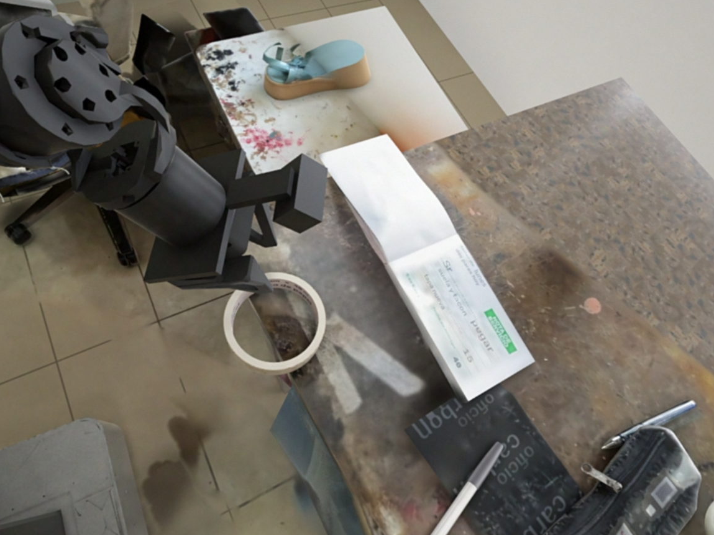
distance from the white pen at pixel column 454, row 510 to the open white receipt book at pixel column 394, row 202 is roughly thirty-two centimetres
distance from the black zipper pouch at pixel column 621, row 499 to the spot at pixel column 205, row 326 is roughly one hundred thirty-six centimetres
distance from the wedge sandal at pixel column 305, row 79 to the spot at pixel column 307, row 69 is roughly two centimetres
